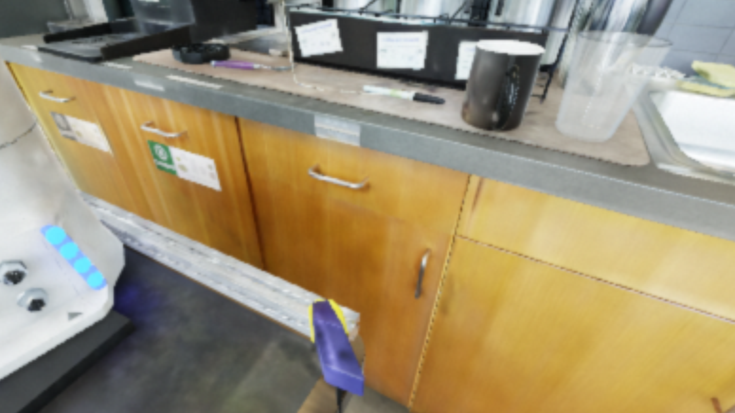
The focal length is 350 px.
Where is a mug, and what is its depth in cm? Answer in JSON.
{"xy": [499, 74], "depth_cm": 41.9}
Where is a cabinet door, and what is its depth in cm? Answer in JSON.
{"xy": [605, 368], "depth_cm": 53.9}
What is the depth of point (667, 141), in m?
0.46
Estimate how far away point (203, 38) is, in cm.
88.9
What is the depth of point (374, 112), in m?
0.52
